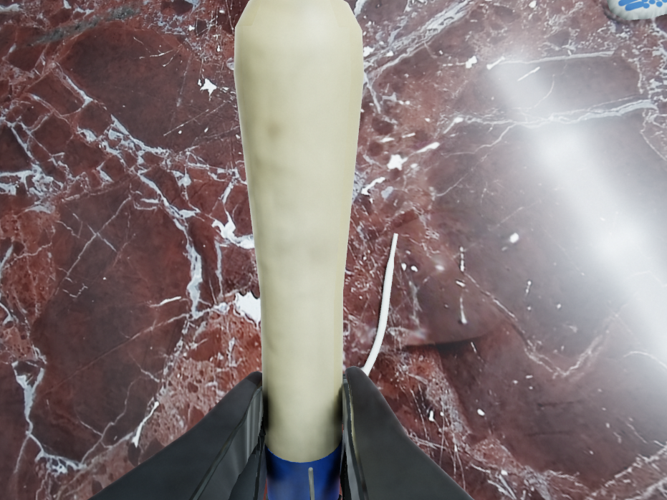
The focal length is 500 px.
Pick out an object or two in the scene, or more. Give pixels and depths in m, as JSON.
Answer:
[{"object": "white shoe lace", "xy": [382, 326], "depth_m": 0.277}]

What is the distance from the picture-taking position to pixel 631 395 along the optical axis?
0.252 m

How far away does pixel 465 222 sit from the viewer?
0.289 meters

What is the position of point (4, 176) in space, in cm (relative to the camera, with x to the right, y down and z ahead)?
(-23.2, -5.2, 35.2)

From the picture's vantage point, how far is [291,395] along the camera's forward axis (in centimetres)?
9.9

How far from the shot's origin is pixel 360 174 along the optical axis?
30.7cm

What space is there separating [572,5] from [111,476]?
39.8 centimetres

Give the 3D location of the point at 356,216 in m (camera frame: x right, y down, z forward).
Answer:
(0.014, -0.020, 0.301)

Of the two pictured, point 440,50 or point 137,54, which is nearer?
point 440,50

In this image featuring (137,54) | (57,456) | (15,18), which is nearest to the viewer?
(57,456)

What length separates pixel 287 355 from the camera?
96 millimetres

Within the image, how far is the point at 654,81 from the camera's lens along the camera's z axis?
29.1cm

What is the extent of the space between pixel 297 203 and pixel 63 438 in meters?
0.289

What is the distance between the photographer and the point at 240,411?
91 millimetres

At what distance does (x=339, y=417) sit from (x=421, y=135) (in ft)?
0.764

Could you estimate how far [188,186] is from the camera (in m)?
0.325

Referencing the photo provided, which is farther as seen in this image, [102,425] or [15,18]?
[15,18]

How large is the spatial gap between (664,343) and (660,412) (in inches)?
1.38
